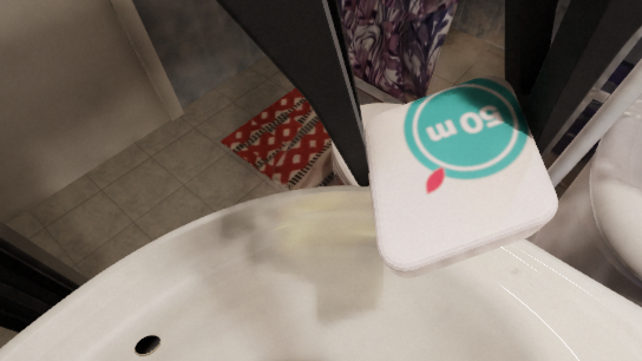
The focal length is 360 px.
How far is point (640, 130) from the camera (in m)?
0.460
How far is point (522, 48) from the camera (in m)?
0.086
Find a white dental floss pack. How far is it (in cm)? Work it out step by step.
Location: (449, 163)
Edges: (371, 205), (535, 145)
Size in pixels = sqrt((535 - 371)**2 + (205 - 145)**2) = 175 px
Real size ~ 4.0 cm
Depth = focal length * real size / size in pixels = 360 * 4.0 / 175 = 8.2 cm
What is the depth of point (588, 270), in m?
0.457
